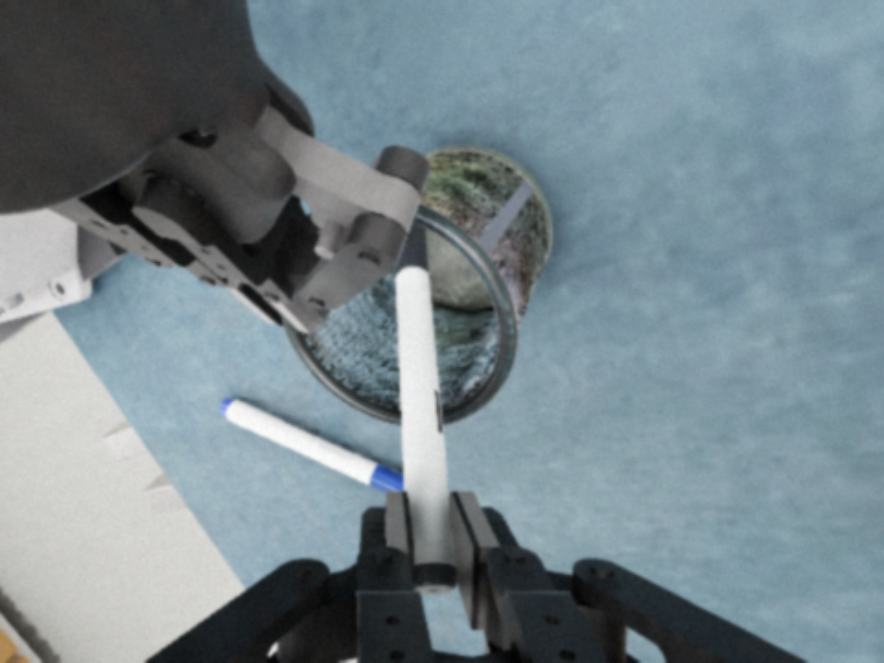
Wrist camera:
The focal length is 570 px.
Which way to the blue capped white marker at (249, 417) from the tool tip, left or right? left
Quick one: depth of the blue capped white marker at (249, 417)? about 38.9 cm
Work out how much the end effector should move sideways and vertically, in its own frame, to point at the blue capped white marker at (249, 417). 9.9 cm left; 2.7 cm down
